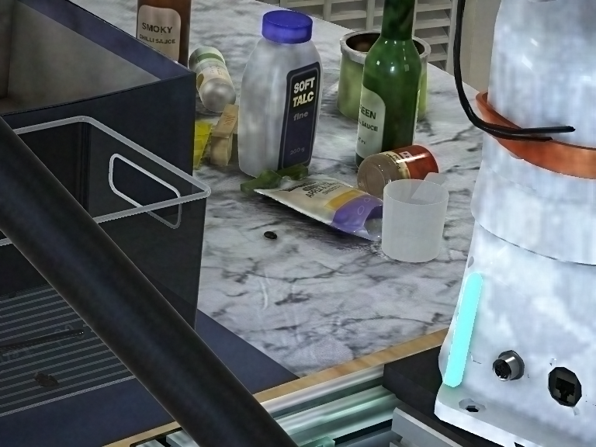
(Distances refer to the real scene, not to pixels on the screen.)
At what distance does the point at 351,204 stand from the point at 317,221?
4.4 cm

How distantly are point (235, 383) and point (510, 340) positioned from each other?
478 millimetres

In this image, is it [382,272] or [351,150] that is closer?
[382,272]

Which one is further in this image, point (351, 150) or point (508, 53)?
point (351, 150)

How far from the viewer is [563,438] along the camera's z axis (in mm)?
1309

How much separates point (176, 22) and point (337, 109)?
0.534 ft

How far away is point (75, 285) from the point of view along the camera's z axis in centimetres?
84.5

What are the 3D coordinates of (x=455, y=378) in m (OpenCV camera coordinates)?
(0.093, 0.091, 1.356)

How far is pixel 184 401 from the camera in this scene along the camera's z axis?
33.87 inches

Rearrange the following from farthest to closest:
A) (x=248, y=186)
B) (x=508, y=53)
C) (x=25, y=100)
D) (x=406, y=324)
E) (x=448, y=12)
(x=448, y=12) → (x=25, y=100) → (x=248, y=186) → (x=406, y=324) → (x=508, y=53)

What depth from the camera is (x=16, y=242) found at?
2.769 ft

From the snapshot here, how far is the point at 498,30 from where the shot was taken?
1306mm

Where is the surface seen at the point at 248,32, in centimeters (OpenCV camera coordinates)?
(-4.8, -18.5, 223.2)

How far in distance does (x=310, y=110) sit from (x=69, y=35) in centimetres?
21.2

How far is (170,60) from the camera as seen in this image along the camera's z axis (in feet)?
5.926

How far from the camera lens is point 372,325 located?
167.6 cm

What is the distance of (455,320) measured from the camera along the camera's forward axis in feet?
4.435
